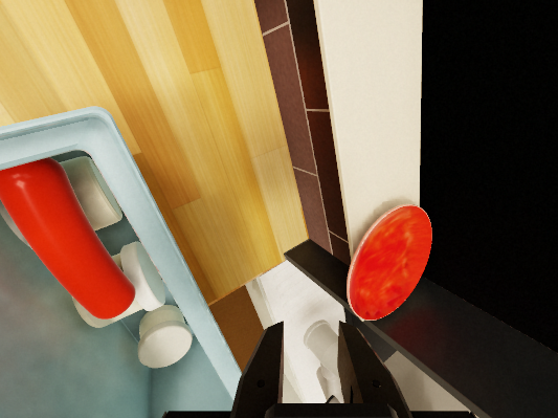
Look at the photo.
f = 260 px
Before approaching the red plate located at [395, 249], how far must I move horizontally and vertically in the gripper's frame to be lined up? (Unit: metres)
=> right 0.074 and up 0.014
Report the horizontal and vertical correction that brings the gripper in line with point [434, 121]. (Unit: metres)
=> right 0.086 and up 0.112
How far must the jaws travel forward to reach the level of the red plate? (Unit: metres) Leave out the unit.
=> 0.091
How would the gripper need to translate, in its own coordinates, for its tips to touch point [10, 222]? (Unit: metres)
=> left 0.164, up 0.053 and forward 0.029
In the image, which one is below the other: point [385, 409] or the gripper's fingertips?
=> point [385, 409]
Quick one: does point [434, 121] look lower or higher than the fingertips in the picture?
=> higher
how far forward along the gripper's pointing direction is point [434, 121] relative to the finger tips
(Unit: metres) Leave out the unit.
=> 0.073
